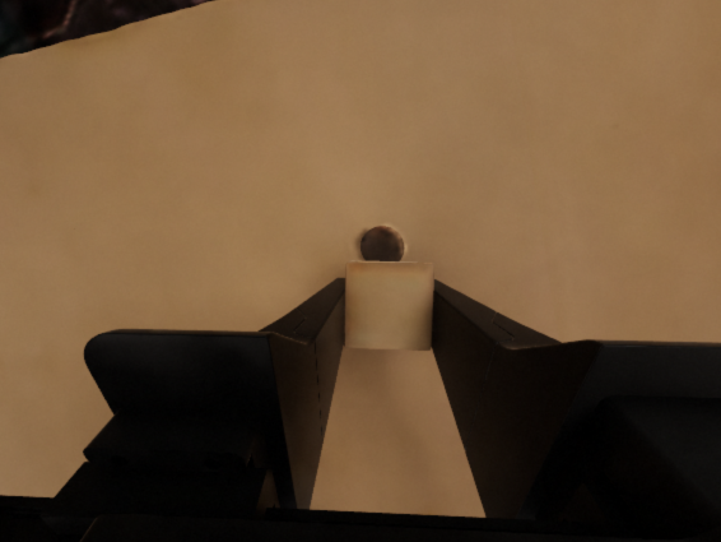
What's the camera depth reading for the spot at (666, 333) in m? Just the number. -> 0.146
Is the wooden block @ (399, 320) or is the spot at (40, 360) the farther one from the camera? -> spot at (40, 360)
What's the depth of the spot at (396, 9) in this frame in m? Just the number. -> 0.140
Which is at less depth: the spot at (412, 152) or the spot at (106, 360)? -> spot at (106, 360)
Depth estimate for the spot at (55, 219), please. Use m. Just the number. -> 0.139
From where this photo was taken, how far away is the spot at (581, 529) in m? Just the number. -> 0.041
